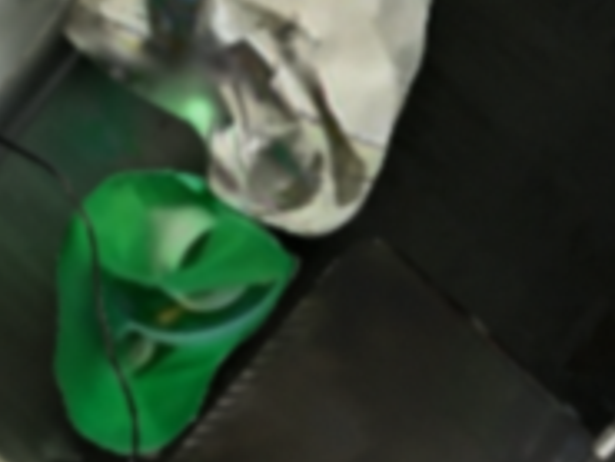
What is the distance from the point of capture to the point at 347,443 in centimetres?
167.6

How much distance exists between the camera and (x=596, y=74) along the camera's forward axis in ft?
8.591

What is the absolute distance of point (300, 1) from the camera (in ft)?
8.425

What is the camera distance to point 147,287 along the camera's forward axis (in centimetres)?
265.2

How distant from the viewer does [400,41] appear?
2567 millimetres

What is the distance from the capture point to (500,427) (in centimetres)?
164.8

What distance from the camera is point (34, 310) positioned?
278.6cm

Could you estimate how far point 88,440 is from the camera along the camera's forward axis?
9.069ft

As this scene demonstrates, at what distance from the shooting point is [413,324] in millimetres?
1667
